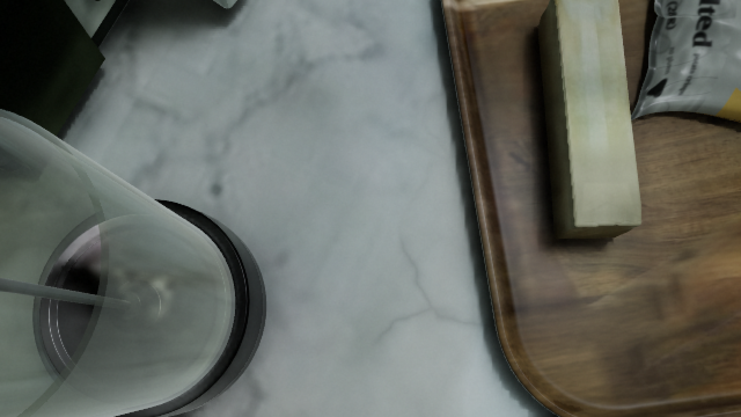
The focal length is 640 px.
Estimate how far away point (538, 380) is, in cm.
30.7
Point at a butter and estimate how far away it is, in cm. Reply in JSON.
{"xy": [602, 144], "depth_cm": 29.5}
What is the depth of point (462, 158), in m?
0.34
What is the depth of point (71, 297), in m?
0.23
